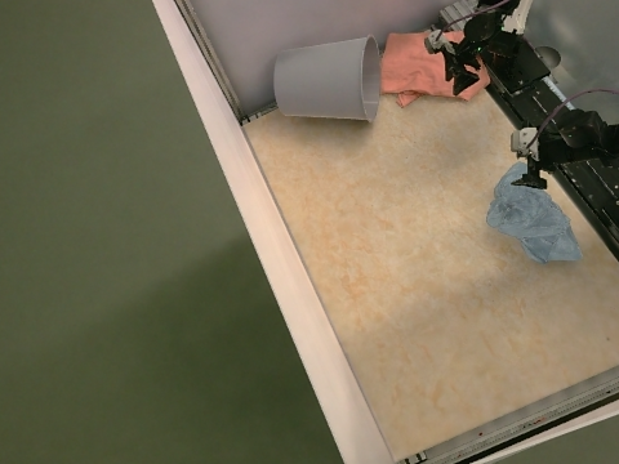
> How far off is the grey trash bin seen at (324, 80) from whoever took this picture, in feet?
Around 5 ft.
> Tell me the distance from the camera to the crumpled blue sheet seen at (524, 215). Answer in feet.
Around 5 ft.
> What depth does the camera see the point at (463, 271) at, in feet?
Around 5 ft.
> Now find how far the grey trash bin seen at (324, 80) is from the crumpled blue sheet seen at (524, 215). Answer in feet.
Around 2 ft.
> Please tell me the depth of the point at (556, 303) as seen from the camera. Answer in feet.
Around 5 ft.
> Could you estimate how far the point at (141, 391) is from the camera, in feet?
Around 7 ft.
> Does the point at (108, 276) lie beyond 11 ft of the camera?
No.
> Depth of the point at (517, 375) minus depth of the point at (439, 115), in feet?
Around -1 ft.
